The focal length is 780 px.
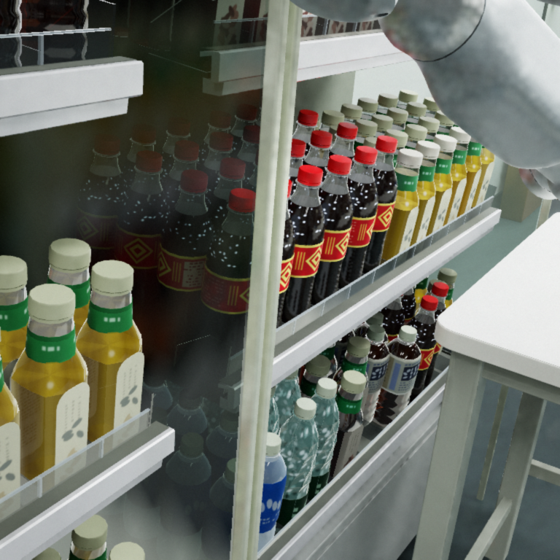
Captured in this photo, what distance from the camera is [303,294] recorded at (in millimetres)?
994

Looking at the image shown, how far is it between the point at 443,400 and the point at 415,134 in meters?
0.516

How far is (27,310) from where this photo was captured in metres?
0.695

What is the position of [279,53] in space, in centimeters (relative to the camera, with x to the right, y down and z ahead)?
(0.0, -17.4, 59.7)

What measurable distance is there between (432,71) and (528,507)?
4.766ft

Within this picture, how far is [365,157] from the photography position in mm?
1042

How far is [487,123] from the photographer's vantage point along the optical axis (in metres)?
0.612

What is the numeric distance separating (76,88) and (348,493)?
0.832 metres

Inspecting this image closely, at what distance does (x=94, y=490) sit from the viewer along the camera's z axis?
2.313ft

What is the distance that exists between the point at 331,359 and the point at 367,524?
281 millimetres

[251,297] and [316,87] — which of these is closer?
[251,297]

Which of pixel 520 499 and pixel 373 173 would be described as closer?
pixel 373 173

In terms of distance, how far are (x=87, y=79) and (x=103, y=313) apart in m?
0.214

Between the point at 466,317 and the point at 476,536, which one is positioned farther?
the point at 476,536

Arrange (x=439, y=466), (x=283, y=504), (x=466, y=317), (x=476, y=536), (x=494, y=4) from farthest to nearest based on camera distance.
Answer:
(x=476, y=536)
(x=283, y=504)
(x=439, y=466)
(x=466, y=317)
(x=494, y=4)

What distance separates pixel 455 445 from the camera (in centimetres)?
97.7

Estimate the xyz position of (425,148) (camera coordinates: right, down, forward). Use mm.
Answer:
(228, -206, 1216)

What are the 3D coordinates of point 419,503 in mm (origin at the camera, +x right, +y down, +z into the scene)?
(276, 442, 1534)

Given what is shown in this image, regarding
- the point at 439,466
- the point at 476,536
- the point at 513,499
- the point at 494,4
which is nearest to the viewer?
the point at 494,4

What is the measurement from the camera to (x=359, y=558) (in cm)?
131.3

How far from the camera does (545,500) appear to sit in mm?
1805

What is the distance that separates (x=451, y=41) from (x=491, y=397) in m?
1.802

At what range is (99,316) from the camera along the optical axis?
27.55 inches
